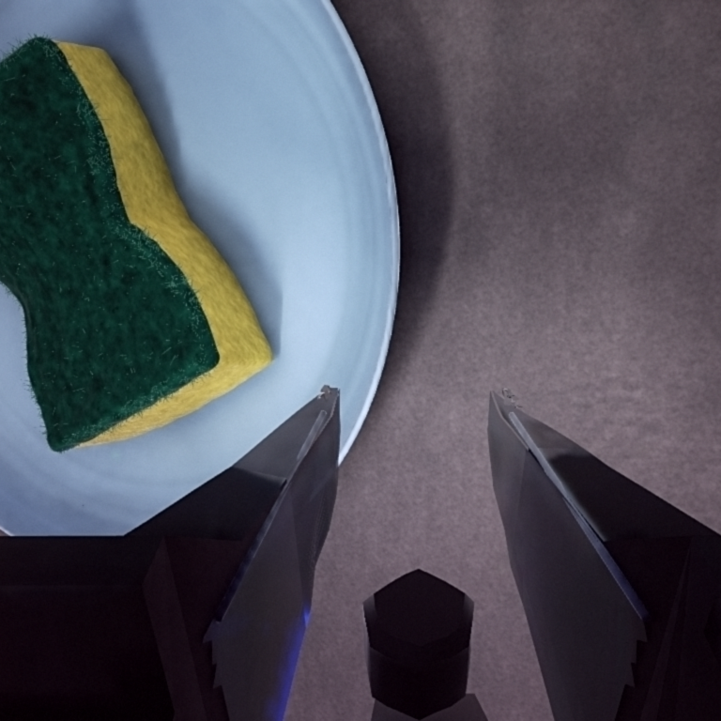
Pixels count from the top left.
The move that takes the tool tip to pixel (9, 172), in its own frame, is 4 inches to the left, 1 inch up and 3 inches forward.
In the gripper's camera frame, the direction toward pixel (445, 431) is down.
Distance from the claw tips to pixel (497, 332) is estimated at 2 inches.
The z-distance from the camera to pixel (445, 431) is 7 inches.
